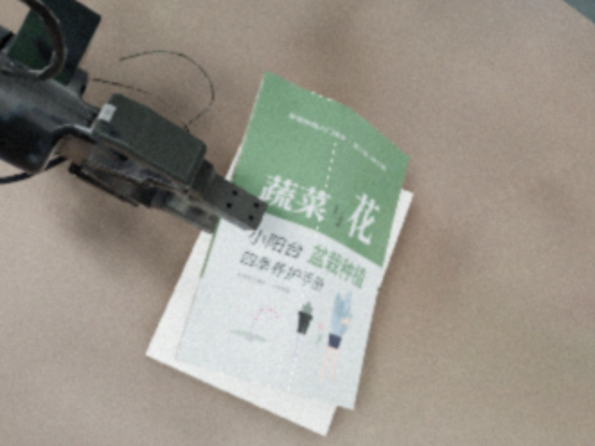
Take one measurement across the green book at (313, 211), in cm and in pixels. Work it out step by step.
True span ≈ 23.6 cm
Edge pixels: (263, 384), (345, 106)
Span in pixels = √((345 - 263)² + (384 - 106)²) = 290 px
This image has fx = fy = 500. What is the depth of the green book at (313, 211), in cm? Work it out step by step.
Depth = focal length × true span / span in pixels = 500 × 23.6 / 290 = 40.7 cm
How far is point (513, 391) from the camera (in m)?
0.462
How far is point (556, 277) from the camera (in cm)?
48.6
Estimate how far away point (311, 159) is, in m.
0.406
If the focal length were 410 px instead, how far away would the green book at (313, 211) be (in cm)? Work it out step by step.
Depth = focal length × true span / span in pixels = 410 × 23.6 / 290 = 33.4 cm
